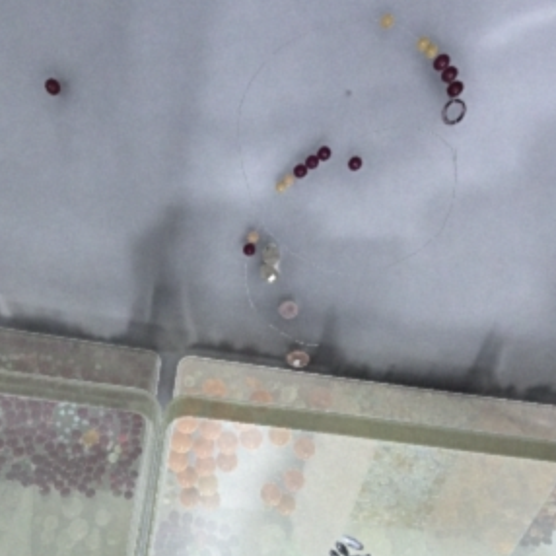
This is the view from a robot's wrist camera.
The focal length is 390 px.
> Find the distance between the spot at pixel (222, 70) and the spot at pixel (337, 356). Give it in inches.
about 3.8 in
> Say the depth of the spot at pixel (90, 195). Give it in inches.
about 4.3 in
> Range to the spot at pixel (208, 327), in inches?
about 5.1 in
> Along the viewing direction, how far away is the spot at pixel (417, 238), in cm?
about 13.9 cm
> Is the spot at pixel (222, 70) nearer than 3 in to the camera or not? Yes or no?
no
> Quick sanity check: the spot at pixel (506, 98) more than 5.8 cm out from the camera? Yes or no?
yes
